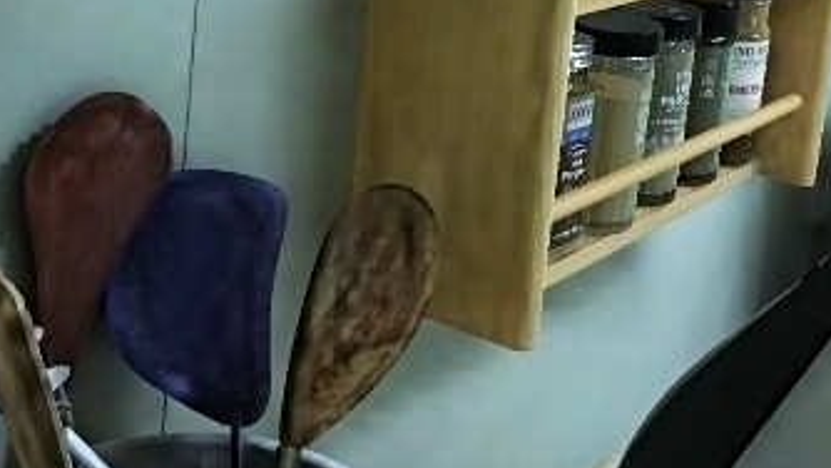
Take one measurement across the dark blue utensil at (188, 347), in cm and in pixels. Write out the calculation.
Actual size ≈ 5.6 cm
Edges: (115, 340), (271, 355)
Apparent size = √((271 − 115)² + (355 − 340)²) = 157 px
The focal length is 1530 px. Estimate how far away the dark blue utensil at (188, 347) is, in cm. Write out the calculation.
Depth = focal length × actual size / apparent size = 1530 × 5.6 / 157 = 54.6 cm
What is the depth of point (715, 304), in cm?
108.9
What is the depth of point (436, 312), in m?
0.667
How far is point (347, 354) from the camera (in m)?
0.567
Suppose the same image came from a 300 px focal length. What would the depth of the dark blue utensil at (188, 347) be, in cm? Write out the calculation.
Depth = focal length × actual size / apparent size = 300 × 5.6 / 157 = 10.7 cm
